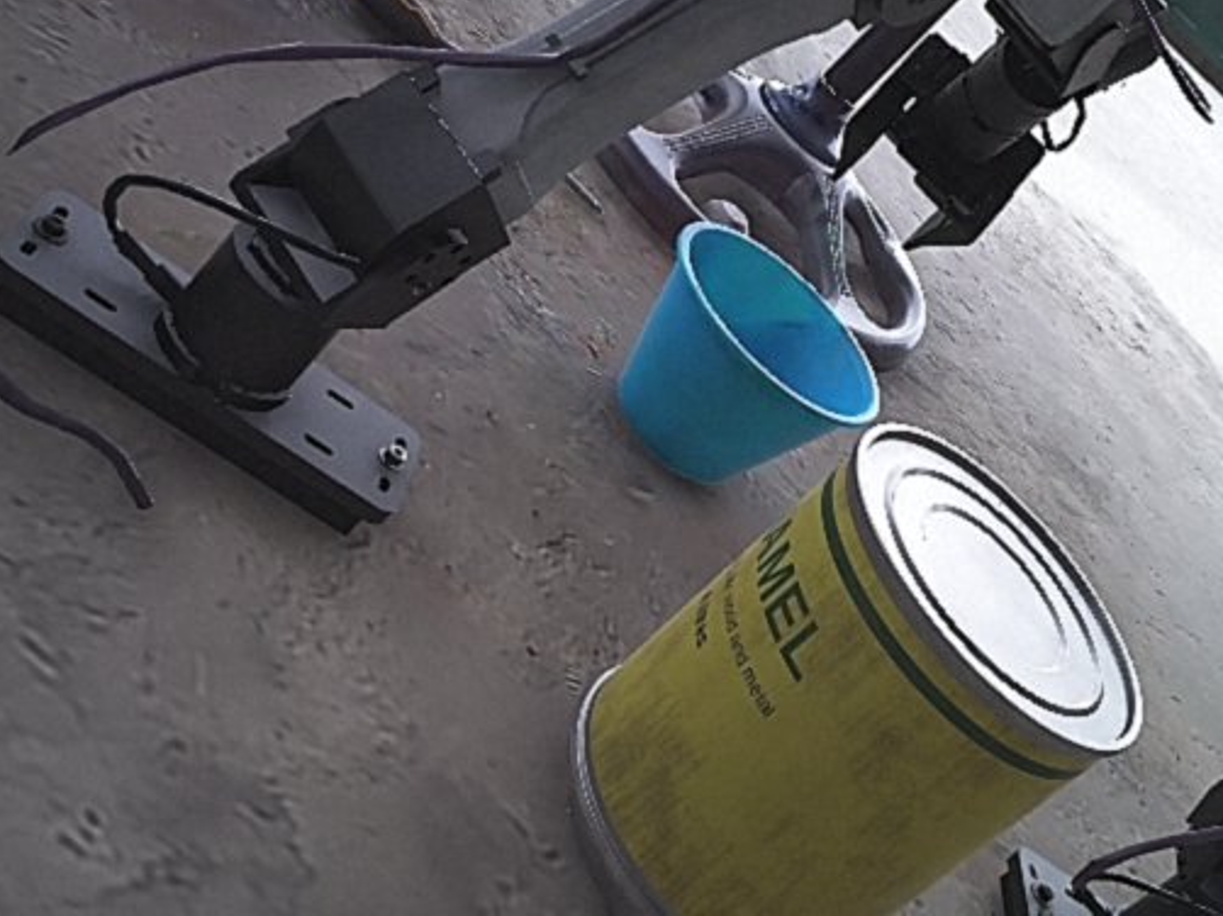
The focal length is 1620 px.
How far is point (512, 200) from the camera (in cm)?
71.3
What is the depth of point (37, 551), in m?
0.613
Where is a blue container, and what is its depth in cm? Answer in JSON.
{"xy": [729, 354], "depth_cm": 93.3}
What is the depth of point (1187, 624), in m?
1.512
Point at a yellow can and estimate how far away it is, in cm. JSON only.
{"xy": [790, 673], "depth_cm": 64.3}
